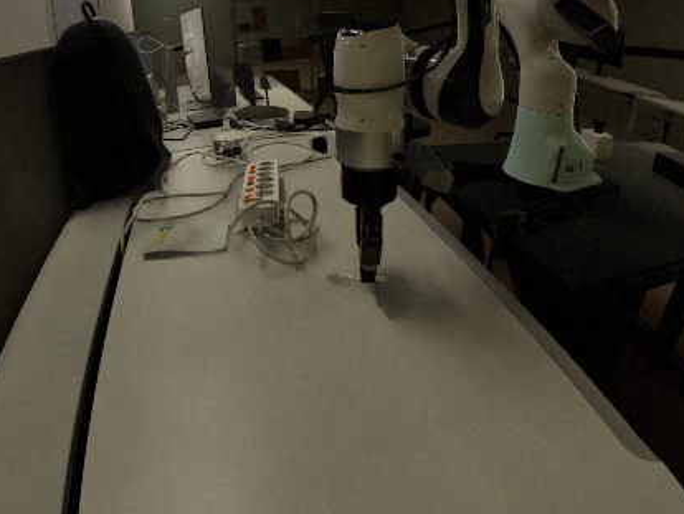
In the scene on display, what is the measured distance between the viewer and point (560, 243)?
2.392 ft

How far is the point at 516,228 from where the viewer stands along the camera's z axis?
75.9 cm

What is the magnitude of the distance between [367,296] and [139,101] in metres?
0.78

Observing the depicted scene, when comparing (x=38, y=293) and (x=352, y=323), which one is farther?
(x=38, y=293)

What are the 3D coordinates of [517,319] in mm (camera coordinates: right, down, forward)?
(244, 83, 599)

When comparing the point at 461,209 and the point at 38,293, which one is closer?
the point at 38,293

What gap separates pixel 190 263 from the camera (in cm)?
73.5

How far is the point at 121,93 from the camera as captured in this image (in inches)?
36.44

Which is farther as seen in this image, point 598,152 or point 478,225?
point 598,152

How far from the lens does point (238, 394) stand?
0.49 metres

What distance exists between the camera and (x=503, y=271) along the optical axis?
30.83 inches

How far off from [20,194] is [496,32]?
800 millimetres

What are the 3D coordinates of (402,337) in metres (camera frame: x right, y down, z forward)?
(0.077, 0.101, 0.571)

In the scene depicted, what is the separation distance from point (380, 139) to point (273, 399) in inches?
12.75

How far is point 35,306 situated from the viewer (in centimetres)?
62.8

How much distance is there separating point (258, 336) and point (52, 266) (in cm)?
47.1

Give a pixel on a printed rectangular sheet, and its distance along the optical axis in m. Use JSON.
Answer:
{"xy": [179, 233], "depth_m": 0.806}

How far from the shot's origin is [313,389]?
1.622 ft

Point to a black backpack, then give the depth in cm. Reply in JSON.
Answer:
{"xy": [113, 162], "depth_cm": 94.7}

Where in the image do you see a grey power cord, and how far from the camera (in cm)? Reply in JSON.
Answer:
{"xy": [245, 210], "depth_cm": 72.1}
